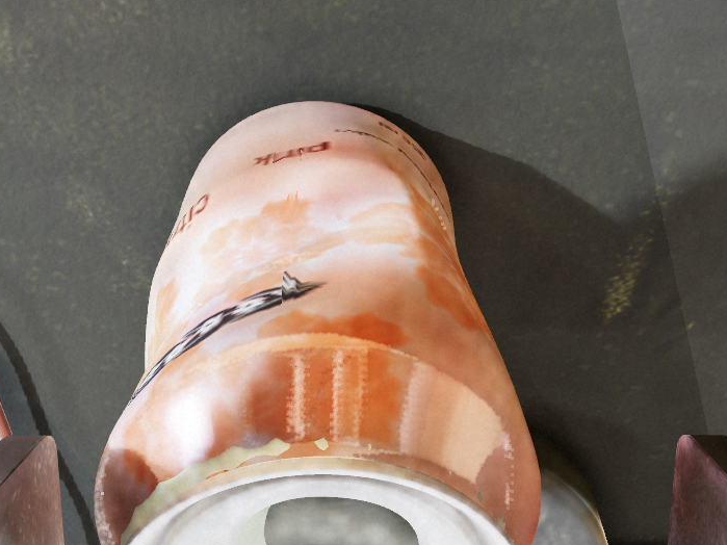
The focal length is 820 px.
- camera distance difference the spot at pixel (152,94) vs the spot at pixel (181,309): 6.1 cm
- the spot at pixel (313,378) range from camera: 10.0 cm
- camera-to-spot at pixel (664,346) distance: 23.0 cm
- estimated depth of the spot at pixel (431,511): 10.1 cm
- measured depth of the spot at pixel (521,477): 11.0 cm
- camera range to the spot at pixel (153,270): 22.0 cm
